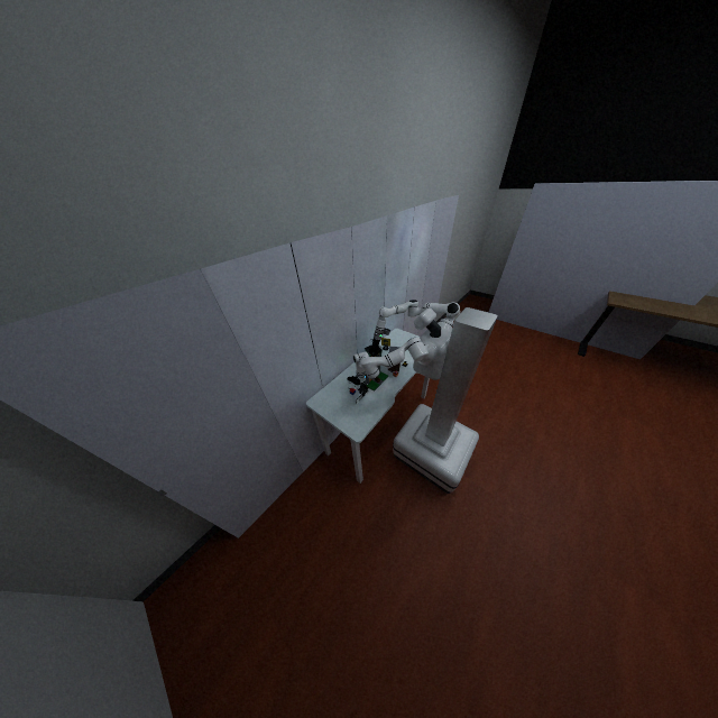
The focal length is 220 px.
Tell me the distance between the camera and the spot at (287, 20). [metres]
approximately 0.86 m

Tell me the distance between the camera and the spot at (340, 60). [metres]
approximately 1.05 m

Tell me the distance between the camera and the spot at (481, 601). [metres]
approximately 1.32 m

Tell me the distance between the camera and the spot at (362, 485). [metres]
approximately 1.84 m

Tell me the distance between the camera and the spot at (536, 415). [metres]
approximately 2.25 m

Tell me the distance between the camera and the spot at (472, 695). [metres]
approximately 1.09 m

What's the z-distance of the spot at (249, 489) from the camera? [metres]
approximately 1.51 m

